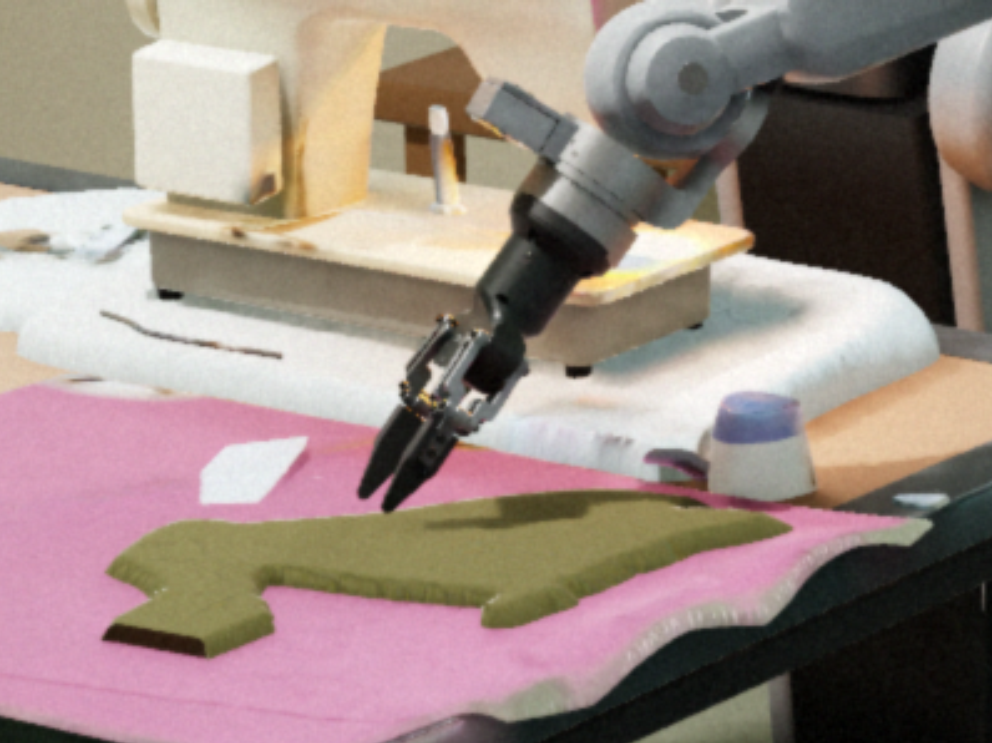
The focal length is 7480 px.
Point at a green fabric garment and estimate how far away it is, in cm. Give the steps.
Position in the image: (464, 557)
Opposite edges: (144, 593), (729, 547)
Size in pixels = sqrt((729 - 144)^2 + (593 - 547)^2) = 587 px
True size: about 35.0 cm
Distance = focal length * true size / size in pixels = 7480 * 35.0 / 587 = 446.0 cm
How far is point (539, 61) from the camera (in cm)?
461.3
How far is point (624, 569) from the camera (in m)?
4.296
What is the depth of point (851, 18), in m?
4.369
